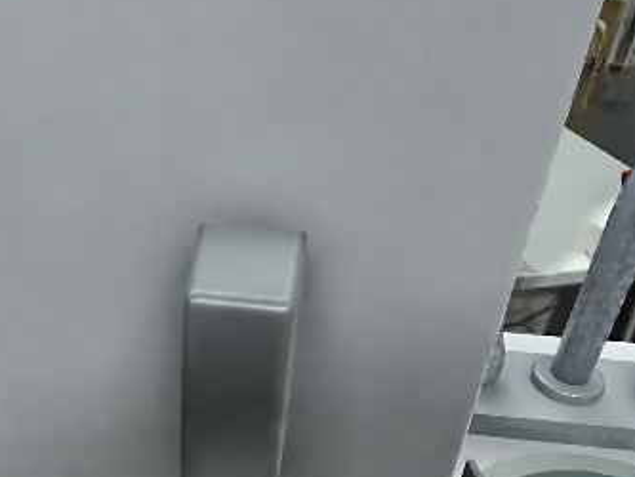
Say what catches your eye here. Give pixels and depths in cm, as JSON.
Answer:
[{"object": "tap spout", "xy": [590, 315], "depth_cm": 36.0}]

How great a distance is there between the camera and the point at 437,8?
0.244 ft

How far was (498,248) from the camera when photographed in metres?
0.087

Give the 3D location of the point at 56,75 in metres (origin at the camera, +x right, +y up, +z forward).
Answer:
(-0.030, 0.019, 0.077)

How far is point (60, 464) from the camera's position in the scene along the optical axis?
0.108 meters

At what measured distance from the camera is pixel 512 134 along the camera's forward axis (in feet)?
0.264

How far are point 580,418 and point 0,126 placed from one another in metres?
0.351

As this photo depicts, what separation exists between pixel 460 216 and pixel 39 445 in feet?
0.251

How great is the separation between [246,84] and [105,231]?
0.088ft

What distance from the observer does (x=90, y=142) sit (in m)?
0.081

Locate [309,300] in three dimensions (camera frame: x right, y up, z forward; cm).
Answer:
(-0.1, -0.9, 9.1)

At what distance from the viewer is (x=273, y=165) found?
0.269ft

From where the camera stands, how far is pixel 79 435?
10.4 centimetres

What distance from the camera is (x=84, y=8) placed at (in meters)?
0.074
